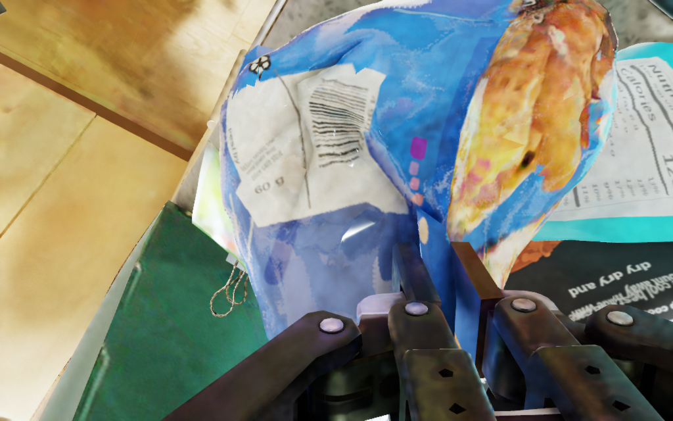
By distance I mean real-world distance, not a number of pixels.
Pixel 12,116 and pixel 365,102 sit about 1.155m from each other.
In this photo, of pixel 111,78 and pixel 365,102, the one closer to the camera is pixel 365,102.
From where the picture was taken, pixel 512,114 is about 0.177m away.
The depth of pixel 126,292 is 0.371m.
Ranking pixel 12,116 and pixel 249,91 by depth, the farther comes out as pixel 12,116.
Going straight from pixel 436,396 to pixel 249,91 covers 0.116m.
